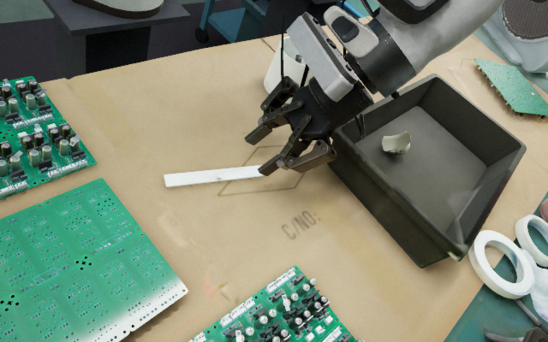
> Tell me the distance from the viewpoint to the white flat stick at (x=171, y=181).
20.8 inches
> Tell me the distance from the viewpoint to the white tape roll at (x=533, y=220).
29.1 inches
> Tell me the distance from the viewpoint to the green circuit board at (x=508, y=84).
42.4 inches
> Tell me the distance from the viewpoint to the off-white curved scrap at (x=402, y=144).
27.6 inches
